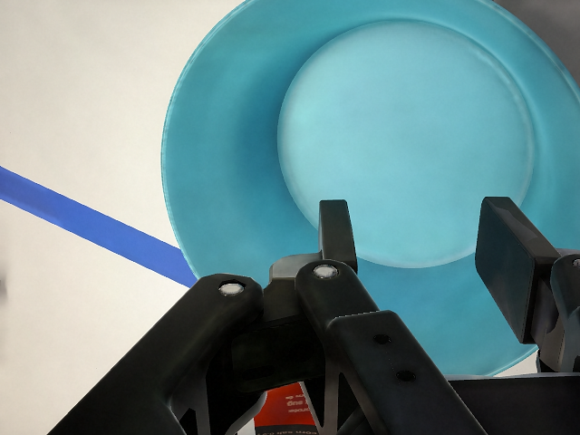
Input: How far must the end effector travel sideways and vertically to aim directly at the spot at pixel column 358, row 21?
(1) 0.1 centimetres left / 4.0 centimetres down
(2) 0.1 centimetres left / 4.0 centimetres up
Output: (2)
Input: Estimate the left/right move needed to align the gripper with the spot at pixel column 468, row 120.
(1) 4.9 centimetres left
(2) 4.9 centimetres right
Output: (2)
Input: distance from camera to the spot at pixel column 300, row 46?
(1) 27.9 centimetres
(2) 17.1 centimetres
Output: (1)
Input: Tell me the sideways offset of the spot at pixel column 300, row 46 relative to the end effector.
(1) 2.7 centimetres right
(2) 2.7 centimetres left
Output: (2)
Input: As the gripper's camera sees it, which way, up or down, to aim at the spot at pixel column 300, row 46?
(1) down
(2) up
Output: (2)
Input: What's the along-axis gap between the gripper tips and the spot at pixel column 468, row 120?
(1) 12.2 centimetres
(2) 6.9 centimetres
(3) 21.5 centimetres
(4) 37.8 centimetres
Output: (1)
